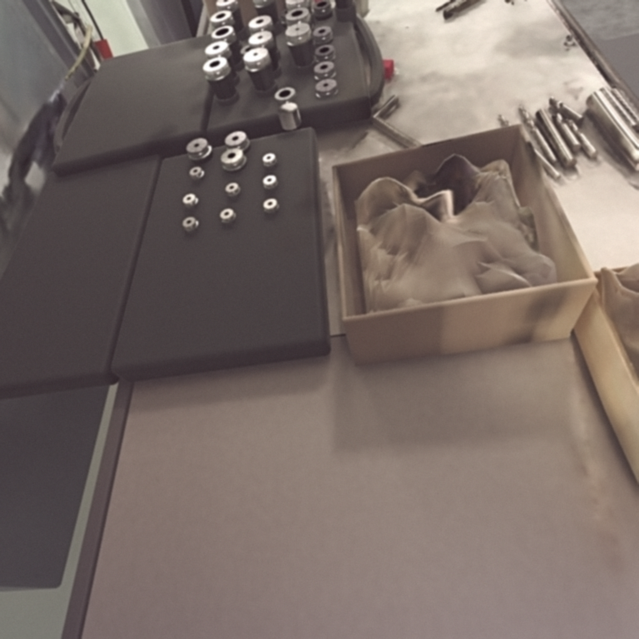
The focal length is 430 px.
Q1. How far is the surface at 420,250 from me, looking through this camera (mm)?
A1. approx. 314 millimeters

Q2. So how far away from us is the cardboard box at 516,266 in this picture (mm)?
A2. approx. 297 millimeters

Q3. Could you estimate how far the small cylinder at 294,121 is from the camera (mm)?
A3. approx. 467 millimeters

